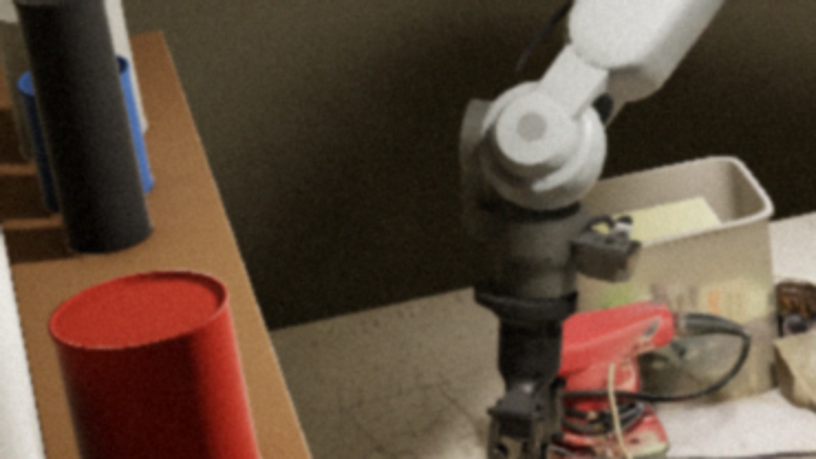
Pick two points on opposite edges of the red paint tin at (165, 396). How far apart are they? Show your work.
True size ≈ 10.7 cm
Edges: (70, 418), (244, 379)
Apparent size = √((244 - 70)² + (418 - 379)²) = 178 px
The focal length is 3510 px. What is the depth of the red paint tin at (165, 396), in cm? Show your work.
Depth = focal length × true size / apparent size = 3510 × 10.7 / 178 = 211.0 cm
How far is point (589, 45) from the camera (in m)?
2.579
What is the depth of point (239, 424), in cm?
212.1
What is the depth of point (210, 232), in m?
2.517
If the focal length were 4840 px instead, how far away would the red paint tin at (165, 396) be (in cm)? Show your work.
Depth = focal length × true size / apparent size = 4840 × 10.7 / 178 = 290.9 cm
